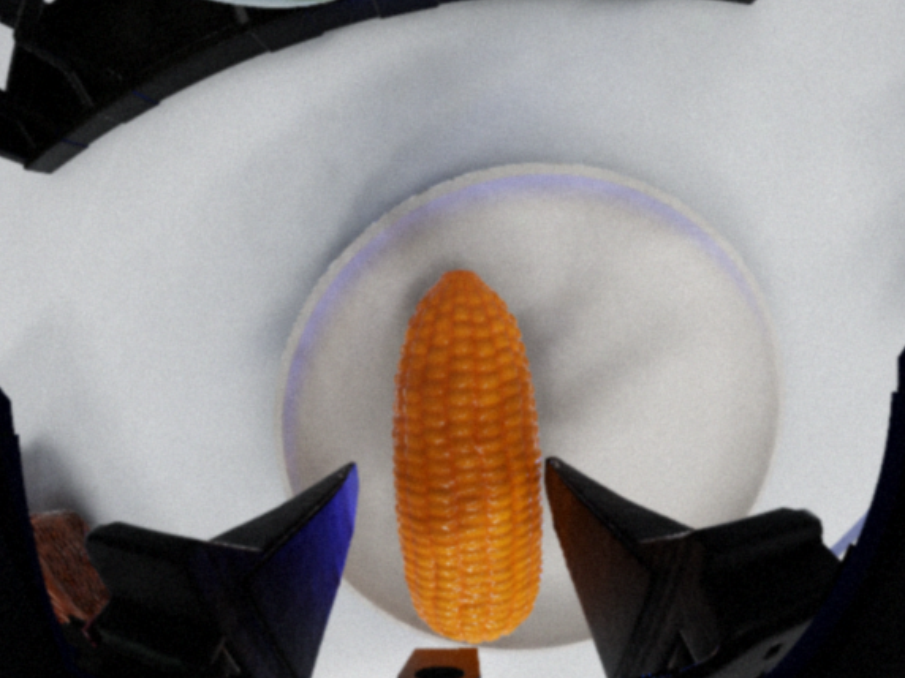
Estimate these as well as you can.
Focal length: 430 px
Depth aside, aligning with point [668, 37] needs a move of 9.7 centimetres right and 17.2 centimetres up.
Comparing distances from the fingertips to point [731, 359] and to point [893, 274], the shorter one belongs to point [731, 359].
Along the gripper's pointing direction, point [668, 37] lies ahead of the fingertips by 5.6 centimetres.
